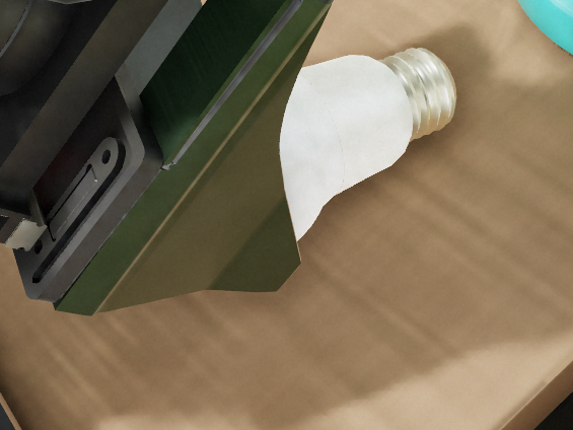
**Tell me the distance from the viewpoint to pixel x=427, y=318. Answer in a sentence.**
The z-distance from the camera to pixel x=427, y=318 is 367 millimeters.

**Tell me the distance from the viewpoint to pixel x=306, y=359. Answer in a sentence.**
The z-distance from the camera to pixel x=306, y=359 is 368 millimeters.

**Tell me the distance from the viewpoint to pixel x=240, y=249. Answer in a sentence.**
The z-distance from the camera to pixel x=240, y=249 is 339 millimeters.

**Tell me the distance from the viewpoint to pixel x=63, y=113. Answer in a sentence.**
The z-distance from the camera to pixel x=63, y=113 is 282 millimeters.

**Tell me the distance from the viewpoint to pixel x=569, y=339. Answer in a sentence.**
The z-distance from the camera to pixel x=569, y=339 is 353 millimeters.

**Tell me the distance from the viewpoint to pixel x=520, y=301. Answer in a sentence.**
The z-distance from the camera to pixel x=520, y=301 is 363 millimeters.

**Report the depth value at pixel x=349, y=29. Answer in a sentence.**
The estimated depth of pixel x=349, y=29 from the camera is 437 millimeters.

